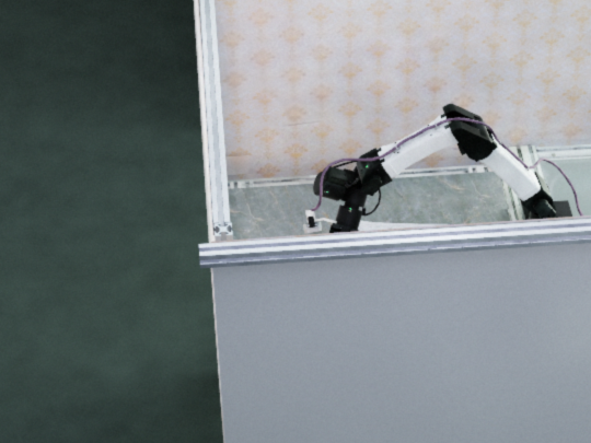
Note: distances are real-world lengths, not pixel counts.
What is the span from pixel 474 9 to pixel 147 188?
66.67 inches

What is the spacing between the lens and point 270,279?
9.626ft

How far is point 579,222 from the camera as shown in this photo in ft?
9.464

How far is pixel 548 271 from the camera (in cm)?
297.7

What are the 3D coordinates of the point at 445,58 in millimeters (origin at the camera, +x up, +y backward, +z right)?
(400, -4236, 370)

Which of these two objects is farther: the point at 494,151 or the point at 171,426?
the point at 171,426

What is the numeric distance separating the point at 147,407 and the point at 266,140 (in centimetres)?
93.6

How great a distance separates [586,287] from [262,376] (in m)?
0.598

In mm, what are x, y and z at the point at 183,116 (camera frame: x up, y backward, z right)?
(352, -5773, -376)

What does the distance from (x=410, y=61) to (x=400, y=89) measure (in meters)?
0.088

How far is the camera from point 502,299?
3.014 metres

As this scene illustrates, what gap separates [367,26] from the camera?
13.618ft

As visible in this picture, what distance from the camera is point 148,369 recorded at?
194.89 inches

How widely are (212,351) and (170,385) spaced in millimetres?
174

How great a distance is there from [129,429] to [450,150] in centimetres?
120.0

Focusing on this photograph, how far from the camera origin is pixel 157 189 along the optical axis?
18.073ft

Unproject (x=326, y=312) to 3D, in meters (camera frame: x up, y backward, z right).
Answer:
(-0.158, -3.001, 0.054)

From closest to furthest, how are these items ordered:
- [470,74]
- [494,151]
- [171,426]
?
[494,151]
[470,74]
[171,426]

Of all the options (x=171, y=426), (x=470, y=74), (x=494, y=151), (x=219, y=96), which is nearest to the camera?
(x=219, y=96)

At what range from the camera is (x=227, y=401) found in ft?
10.317

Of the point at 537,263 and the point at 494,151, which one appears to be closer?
the point at 537,263

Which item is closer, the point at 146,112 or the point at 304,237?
the point at 304,237

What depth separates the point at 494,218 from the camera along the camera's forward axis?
4.250 meters
